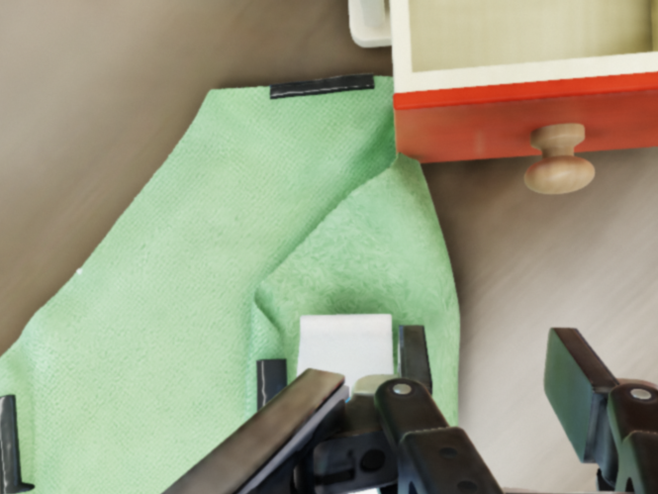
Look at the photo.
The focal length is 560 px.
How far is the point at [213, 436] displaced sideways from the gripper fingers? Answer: Just about 10.9 cm left.
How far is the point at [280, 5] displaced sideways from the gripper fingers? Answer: Just about 8.0 cm left.
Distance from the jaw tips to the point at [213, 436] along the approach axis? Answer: Still 6.6 cm.
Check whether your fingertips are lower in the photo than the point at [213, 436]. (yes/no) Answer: No.
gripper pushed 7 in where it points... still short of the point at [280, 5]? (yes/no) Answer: No
